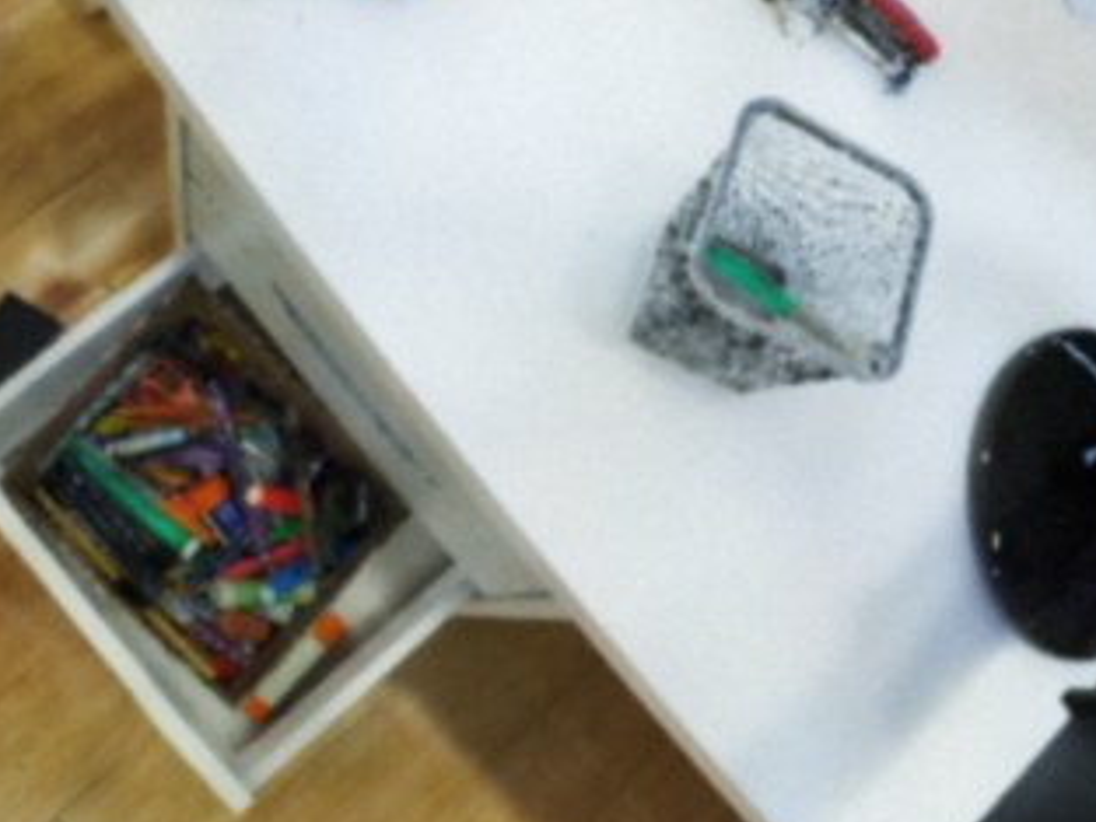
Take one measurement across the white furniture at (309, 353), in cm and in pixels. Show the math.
True size ≈ 32.0 cm
Opposite edges: (189, 203), (503, 594)
Apparent size = √((503 − 189)² + (594 − 203)²) = 501 px
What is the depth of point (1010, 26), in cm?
64.0
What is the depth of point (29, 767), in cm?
95.1
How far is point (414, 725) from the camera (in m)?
1.126
